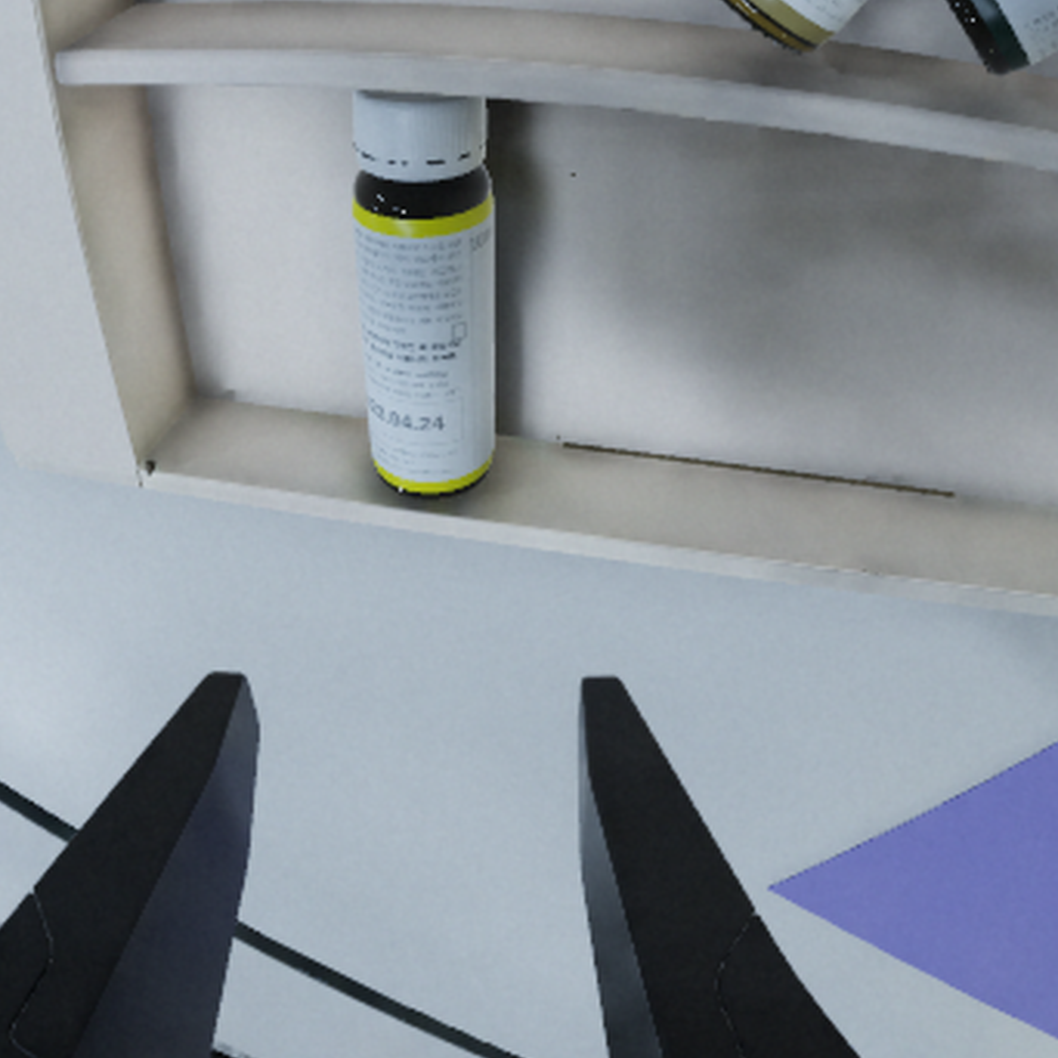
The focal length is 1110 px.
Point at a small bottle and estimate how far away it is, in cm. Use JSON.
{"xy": [431, 236], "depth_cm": 17.3}
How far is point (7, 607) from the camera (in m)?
0.305
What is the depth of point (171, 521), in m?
0.266
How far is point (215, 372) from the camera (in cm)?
23.1
